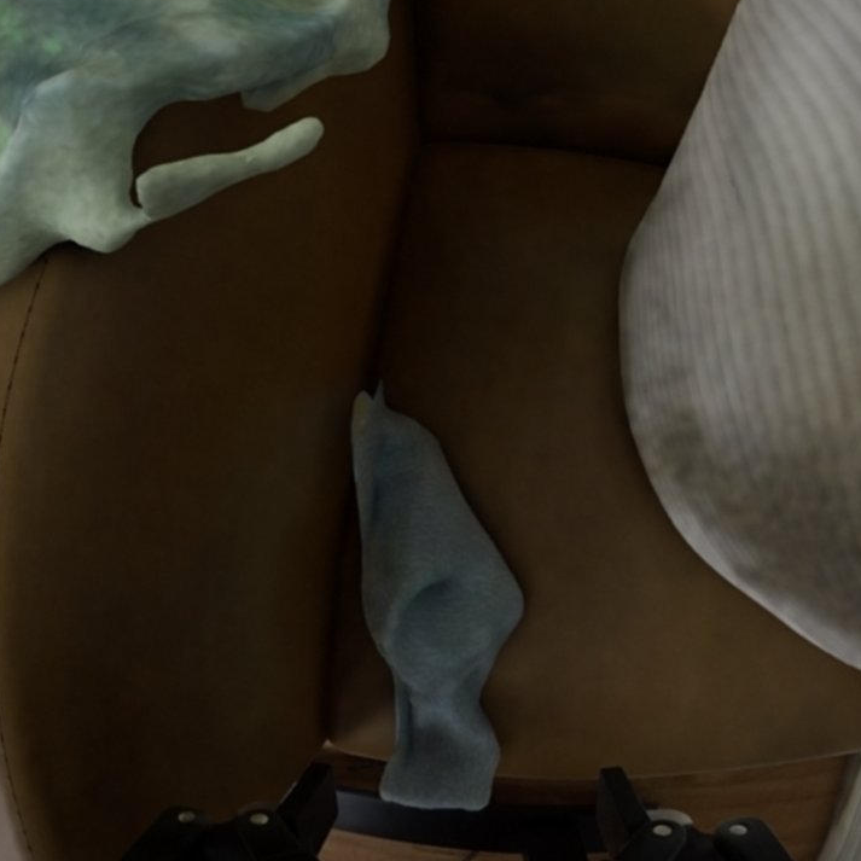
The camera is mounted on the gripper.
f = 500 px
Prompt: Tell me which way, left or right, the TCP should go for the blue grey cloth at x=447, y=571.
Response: left

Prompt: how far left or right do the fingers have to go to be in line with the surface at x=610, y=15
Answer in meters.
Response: right: 0.089

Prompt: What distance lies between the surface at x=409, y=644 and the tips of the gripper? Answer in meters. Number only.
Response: 0.083

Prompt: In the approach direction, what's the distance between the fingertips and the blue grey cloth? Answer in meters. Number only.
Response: 0.080

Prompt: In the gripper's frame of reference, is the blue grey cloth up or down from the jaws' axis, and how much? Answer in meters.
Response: up: 0.069

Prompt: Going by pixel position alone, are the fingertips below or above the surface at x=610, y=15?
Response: below

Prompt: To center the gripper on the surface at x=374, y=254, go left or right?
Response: left

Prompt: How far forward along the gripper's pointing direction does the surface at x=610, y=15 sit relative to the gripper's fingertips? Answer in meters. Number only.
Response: 0.029

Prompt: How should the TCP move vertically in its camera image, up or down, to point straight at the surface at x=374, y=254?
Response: up

